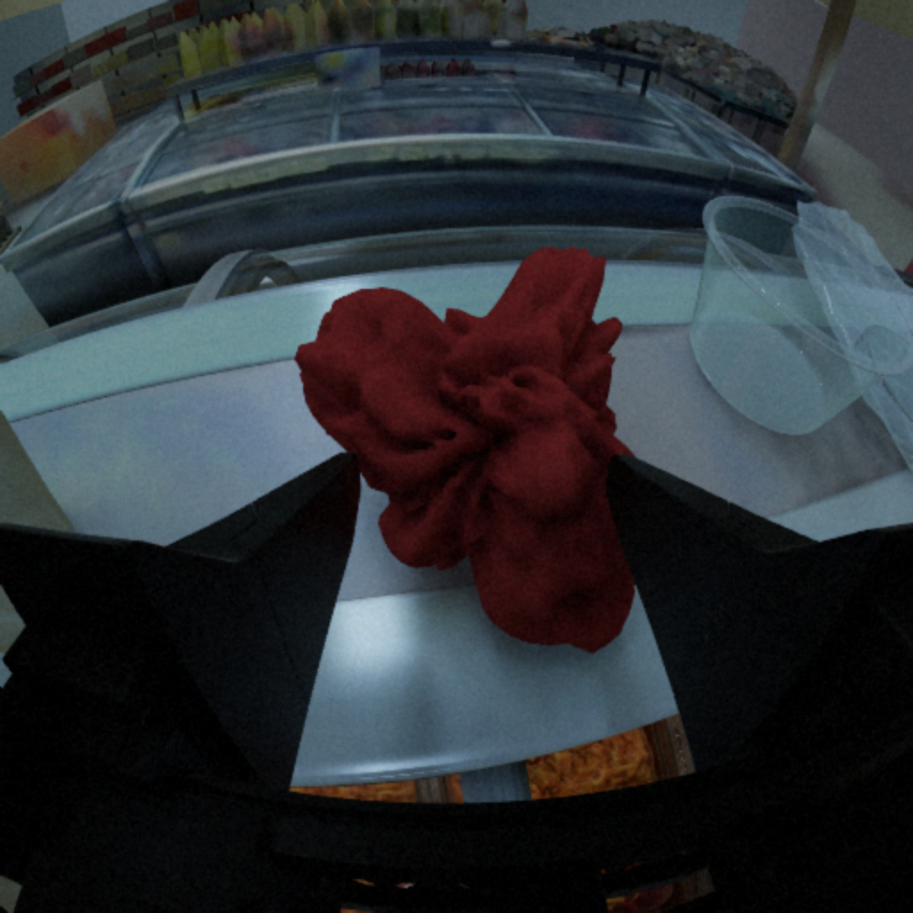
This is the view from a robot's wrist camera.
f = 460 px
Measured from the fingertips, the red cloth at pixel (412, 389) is 31 mm away.
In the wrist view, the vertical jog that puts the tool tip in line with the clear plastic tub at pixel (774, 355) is 16 mm up.
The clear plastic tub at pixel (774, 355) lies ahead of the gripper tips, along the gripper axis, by 81 mm.
